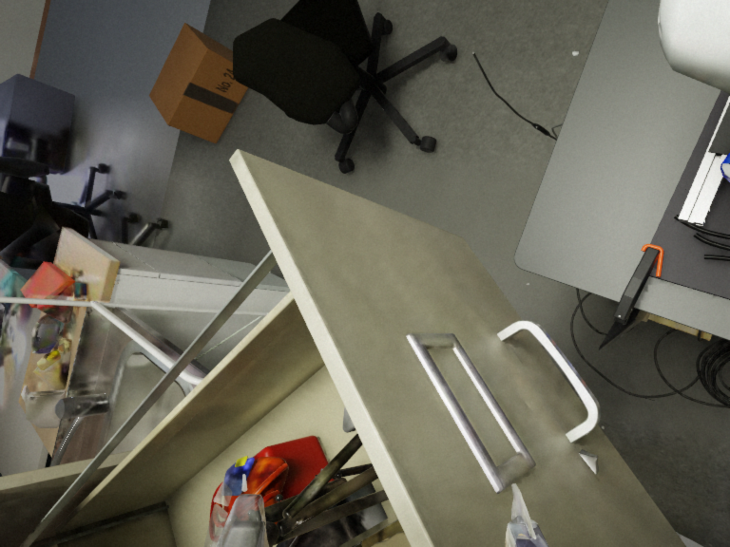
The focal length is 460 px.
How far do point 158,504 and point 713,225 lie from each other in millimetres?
895

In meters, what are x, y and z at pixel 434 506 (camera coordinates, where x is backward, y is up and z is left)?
(-0.180, -0.092, -0.028)

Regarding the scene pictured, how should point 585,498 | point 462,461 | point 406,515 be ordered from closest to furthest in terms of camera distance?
point 406,515 → point 462,461 → point 585,498

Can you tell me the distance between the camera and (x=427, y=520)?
0.172 m

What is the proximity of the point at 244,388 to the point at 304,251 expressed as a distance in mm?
328

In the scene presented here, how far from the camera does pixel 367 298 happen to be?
0.253 metres

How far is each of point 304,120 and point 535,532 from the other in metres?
1.449

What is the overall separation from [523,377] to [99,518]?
0.653 meters

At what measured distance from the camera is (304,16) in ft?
5.164

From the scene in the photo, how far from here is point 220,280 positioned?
5.270ft

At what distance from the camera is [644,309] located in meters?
0.603

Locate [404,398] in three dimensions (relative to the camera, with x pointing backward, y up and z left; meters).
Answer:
(-0.215, -0.059, -0.019)

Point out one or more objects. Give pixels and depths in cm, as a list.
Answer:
- dark rod (298, 509): 33.2 cm
- chair (265, 58): 131.7 cm

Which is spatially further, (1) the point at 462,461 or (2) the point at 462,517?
(1) the point at 462,461

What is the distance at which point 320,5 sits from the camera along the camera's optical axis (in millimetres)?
1530

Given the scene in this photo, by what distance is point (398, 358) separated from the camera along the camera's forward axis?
235 mm

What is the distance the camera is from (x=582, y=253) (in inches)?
25.85

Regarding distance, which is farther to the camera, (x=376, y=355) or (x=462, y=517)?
(x=376, y=355)
